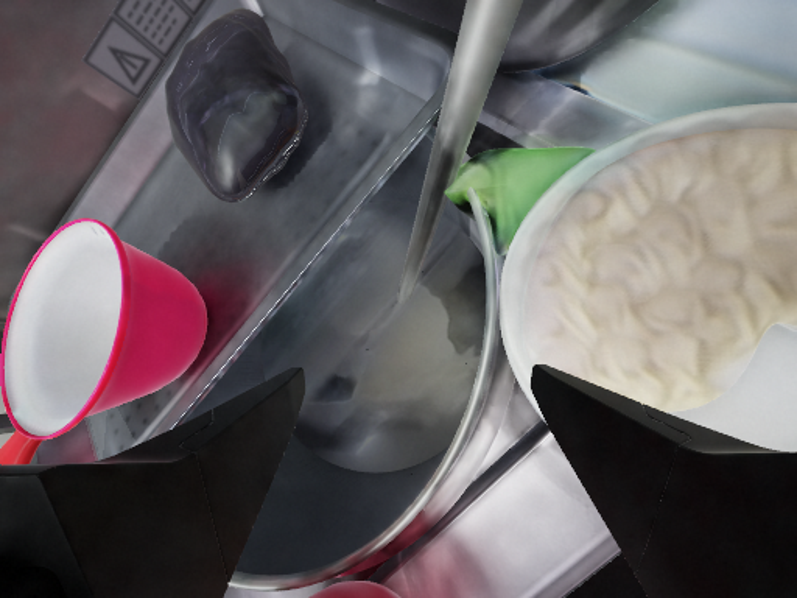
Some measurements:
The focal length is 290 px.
**Do we move right or left to line up with the point at x=358, y=100?**
left

**Do we move right or left to line up with the long metal handle at x=470, y=66?**
right

**Do we move right or left to line up with the green cloth at x=528, y=172?**
right

**Do we move right or left to line up with the white plate at x=786, y=117?**
right

**Do we move right or left to line up with the point at x=391, y=10?**
left

